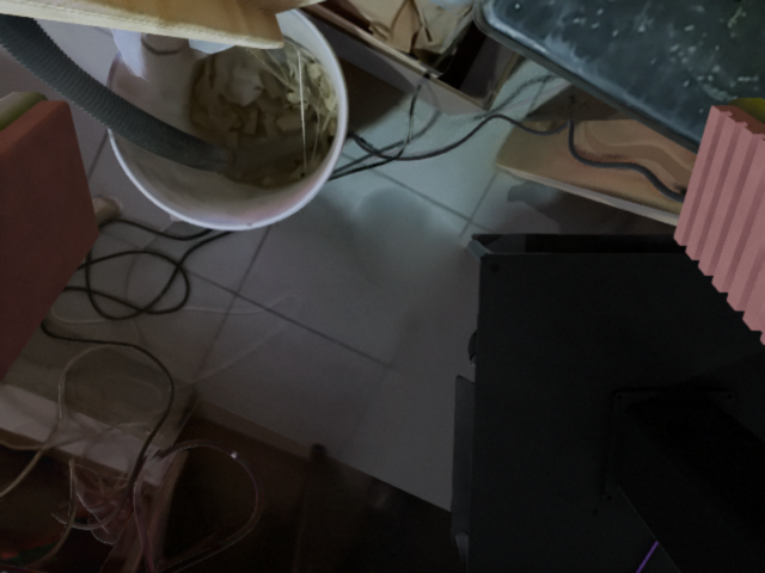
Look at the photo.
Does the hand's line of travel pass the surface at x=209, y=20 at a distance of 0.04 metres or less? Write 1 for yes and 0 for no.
0
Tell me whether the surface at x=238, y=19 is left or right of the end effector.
left
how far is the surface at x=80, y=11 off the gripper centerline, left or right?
0.067 metres to the left
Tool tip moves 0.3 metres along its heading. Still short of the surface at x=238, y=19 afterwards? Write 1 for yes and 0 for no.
0
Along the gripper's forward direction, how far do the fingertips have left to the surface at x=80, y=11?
0.065 metres
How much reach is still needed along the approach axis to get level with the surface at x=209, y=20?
0.153 metres
